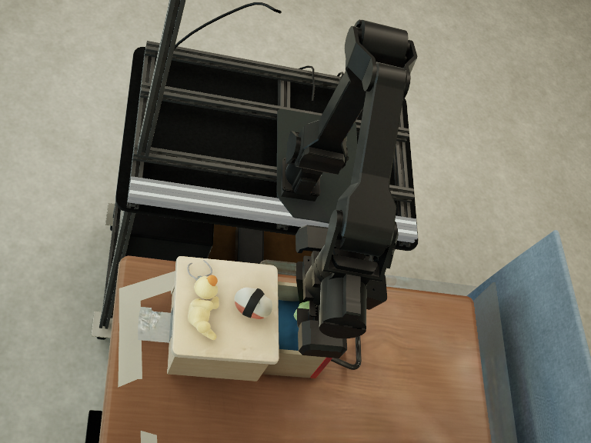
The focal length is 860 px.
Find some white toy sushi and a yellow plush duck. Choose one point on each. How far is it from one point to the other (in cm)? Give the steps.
White toy sushi: pixel (251, 308), depth ≈ 119.2 cm
Yellow plush duck: pixel (202, 309), depth ≈ 117.7 cm
Offset in the image plane ≈ 6.6 cm
Depth offset = 119.2 - 117.7 = 1.5 cm
Straight-line distance = √(offset in the image plane² + depth offset²) = √(6.6² + 1.5²) = 6.8 cm
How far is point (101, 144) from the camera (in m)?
2.197
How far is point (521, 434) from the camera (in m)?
1.379
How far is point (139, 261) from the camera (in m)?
1.329
